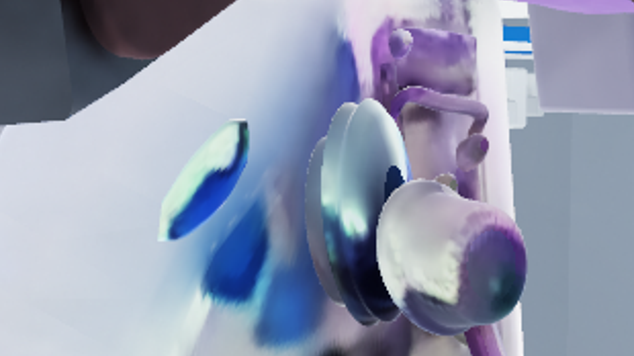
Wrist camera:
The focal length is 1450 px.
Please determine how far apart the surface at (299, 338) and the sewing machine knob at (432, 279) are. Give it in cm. ~3.1 centimetres
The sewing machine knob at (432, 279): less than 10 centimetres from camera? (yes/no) no
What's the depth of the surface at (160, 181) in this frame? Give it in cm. ~26.1 centimetres
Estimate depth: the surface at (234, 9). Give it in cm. ~28.0 centimetres
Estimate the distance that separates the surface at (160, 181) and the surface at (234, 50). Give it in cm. ~3.0 centimetres
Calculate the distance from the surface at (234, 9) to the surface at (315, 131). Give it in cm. ~3.9 centimetres
